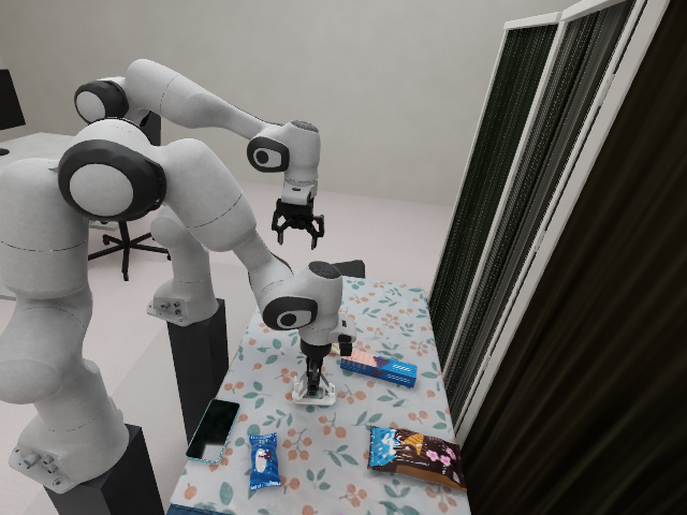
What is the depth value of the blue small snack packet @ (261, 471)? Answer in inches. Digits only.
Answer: 29.4
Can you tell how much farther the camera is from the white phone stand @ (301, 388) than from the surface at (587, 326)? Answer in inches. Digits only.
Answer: 9.6
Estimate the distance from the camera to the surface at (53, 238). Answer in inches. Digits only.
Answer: 18.8
